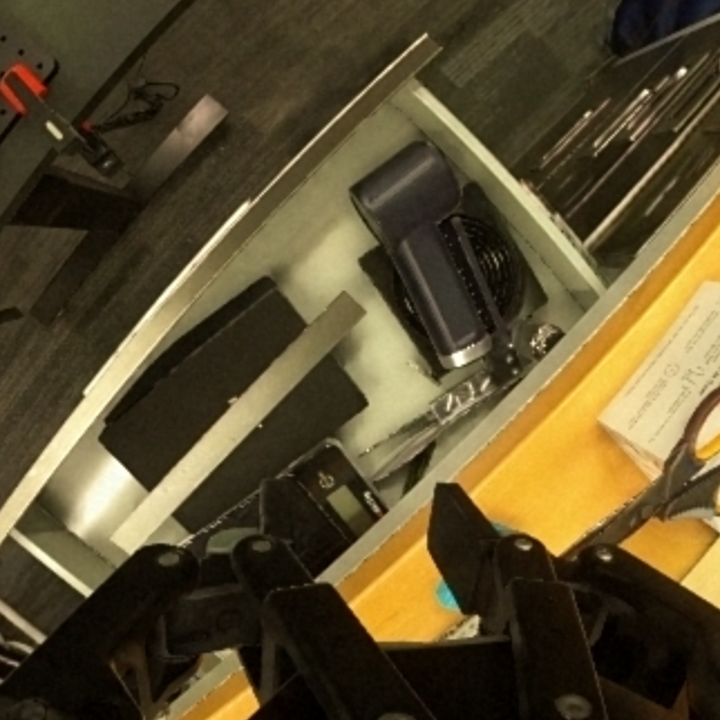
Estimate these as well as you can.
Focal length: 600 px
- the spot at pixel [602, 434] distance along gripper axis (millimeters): 192
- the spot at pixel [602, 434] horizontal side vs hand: right
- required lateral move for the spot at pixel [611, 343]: right
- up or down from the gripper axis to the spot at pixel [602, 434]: down
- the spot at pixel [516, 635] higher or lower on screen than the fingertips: lower
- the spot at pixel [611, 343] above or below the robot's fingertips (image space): above
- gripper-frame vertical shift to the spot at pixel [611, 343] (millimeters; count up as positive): 19
